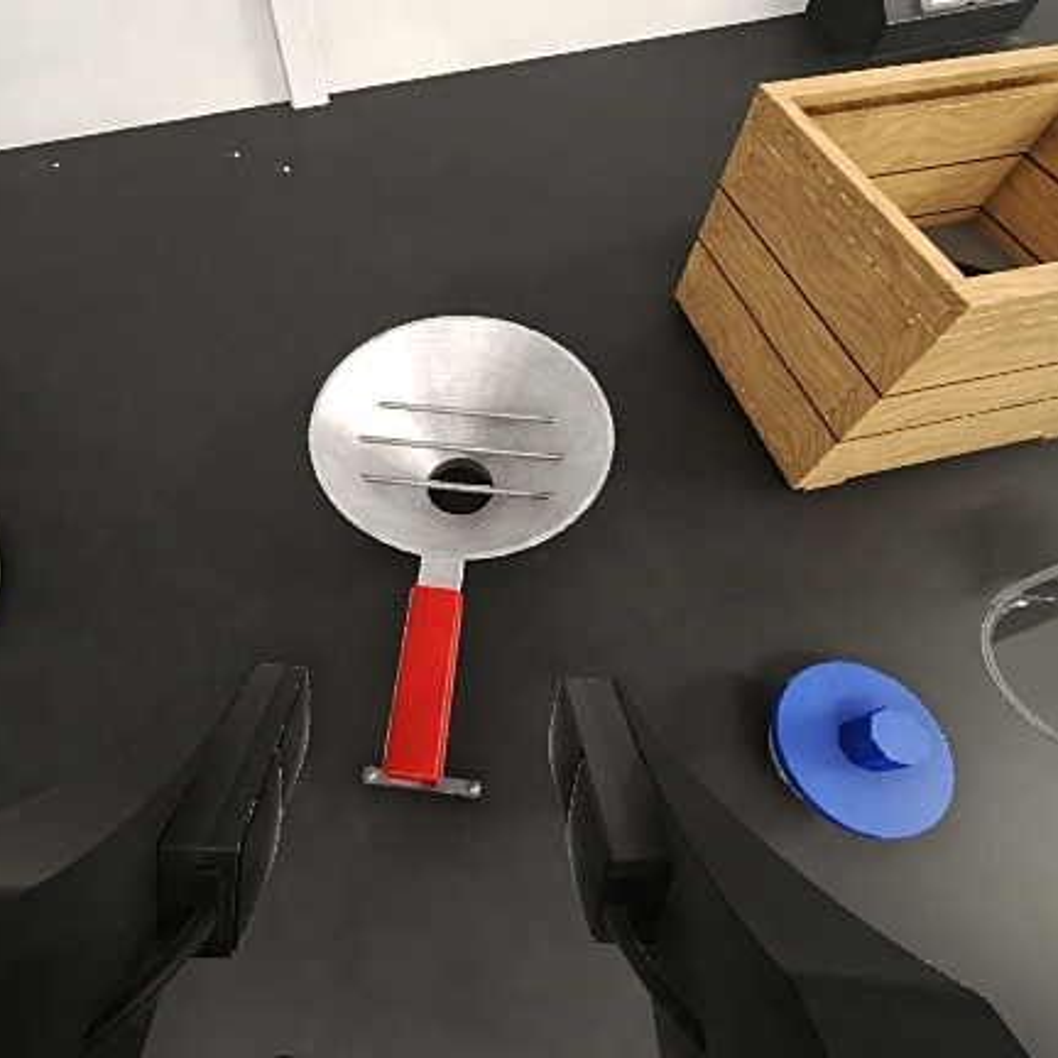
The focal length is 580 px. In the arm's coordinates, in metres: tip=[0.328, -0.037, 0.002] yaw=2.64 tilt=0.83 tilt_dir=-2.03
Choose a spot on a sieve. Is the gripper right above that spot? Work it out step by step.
Sieve: at (547, 466)
Going straight down, the gripper lands at: (440, 738)
Offset right in the image ~ 0.037 m
Offset up in the image ~ 0.110 m
Image right, in the arm's axes = (cos(yaw), sin(yaw)) = (cos(2.64), sin(2.64)) = (-0.877, 0.481)
Image up, in the arm's axes = (-sin(yaw), cos(yaw)) = (-0.481, -0.877)
Move = offset right * image right + offset up * image up = 0.037 * (-0.877, 0.481) + 0.110 * (-0.481, -0.877) = (-0.085, -0.079) m
Goal = tip + move = (0.328, -0.037) + (-0.085, -0.079) = (0.243, -0.116) m
Distance to move = sqrt((-0.085)**2 + (-0.079)**2) = 0.116 m
Lined up (within 0.02 m)? 0.116 >= 0.02, so no
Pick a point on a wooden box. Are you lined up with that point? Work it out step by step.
Wooden box: at (1027, 228)
Going straight down, the gripper lands at: (440, 738)
Offset right in the image ~ 0.268 m
Offset up in the image ~ 0.251 m
Image right, in the arm's axes = (cos(yaw), sin(yaw)) = (cos(2.64), sin(2.64)) = (-0.877, 0.481)
Image up, in the arm's axes = (-sin(yaw), cos(yaw)) = (-0.481, -0.877)
Move = offset right * image right + offset up * image up = 0.268 * (-0.877, 0.481) + 0.251 * (-0.481, -0.877) = (-0.356, -0.091) m
Goal = tip + move = (0.328, -0.037) + (-0.356, -0.091) = (-0.028, -0.128) m
Distance to move = sqrt((-0.356)**2 + (-0.091)**2) = 0.367 m
Lined up (within 0.02 m)? 0.367 >= 0.02, so no
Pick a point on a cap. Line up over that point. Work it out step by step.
Cap: at (858, 780)
Going straight down, the gripper lands at: (440, 738)
Offset right in the image ~ 0.132 m
Offset up in the image ~ -0.001 m
Image right, in the arm's axes = (cos(yaw), sin(yaw)) = (cos(2.64), sin(2.64)) = (-0.877, 0.481)
Image up, in the arm's axes = (-sin(yaw), cos(yaw)) = (-0.481, -0.877)
Move = offset right * image right + offset up * image up = 0.132 * (-0.877, 0.481) + (-0.001) * (-0.481, -0.877) = (-0.115, 0.064) m
Goal = tip + move = (0.328, -0.037) + (-0.115, 0.064) = (0.213, 0.027) m
Distance to move = sqrt((-0.115)**2 + 0.064**2) = 0.132 m
Lined up already (within 0.02 m)? 0.132 >= 0.02, so no
